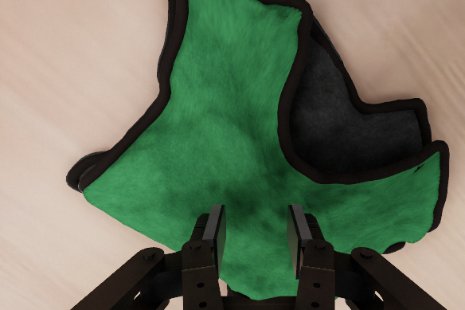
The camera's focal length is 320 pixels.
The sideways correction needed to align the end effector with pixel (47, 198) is 5.7 in left.
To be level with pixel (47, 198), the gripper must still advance 1.9 in.
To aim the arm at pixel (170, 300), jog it 2.7 in left and 3.9 in down.
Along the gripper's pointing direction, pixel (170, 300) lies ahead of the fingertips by 1.9 in.
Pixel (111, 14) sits 5.7 in from the gripper's fingertips.
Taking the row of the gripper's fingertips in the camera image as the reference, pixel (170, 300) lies below it.
